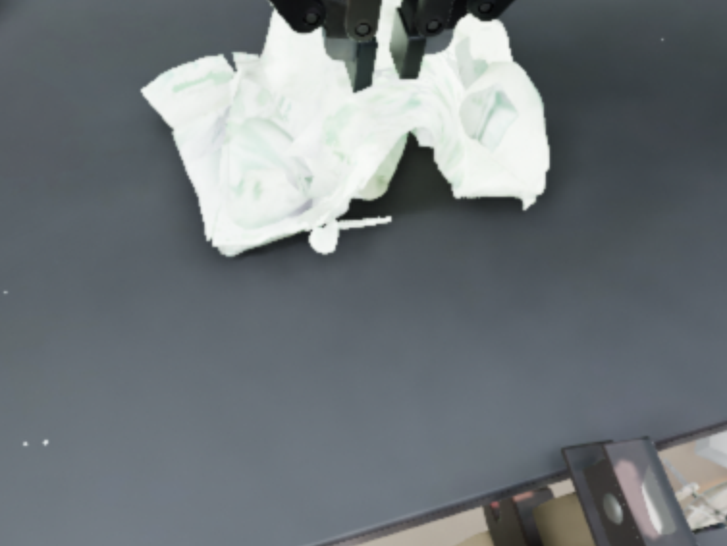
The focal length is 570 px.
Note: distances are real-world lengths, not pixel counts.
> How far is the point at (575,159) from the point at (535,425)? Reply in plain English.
The distance from the point at (575,159) to the point at (535,425) is 0.140 meters.
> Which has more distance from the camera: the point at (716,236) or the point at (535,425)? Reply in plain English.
Of the point at (535,425) and the point at (716,236), the more distant from the viewpoint is the point at (716,236).
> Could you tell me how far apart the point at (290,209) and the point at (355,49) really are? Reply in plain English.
The straight-line distance between the point at (290,209) and the point at (355,49) is 0.068 meters.
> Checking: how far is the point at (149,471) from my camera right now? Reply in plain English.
The point at (149,471) sits 0.196 meters from the camera.
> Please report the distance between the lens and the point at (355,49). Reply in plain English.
The photo places the point at (355,49) at a depth of 0.203 meters.
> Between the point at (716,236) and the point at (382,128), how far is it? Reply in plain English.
The point at (382,128) and the point at (716,236) sit about 0.172 meters from each other.
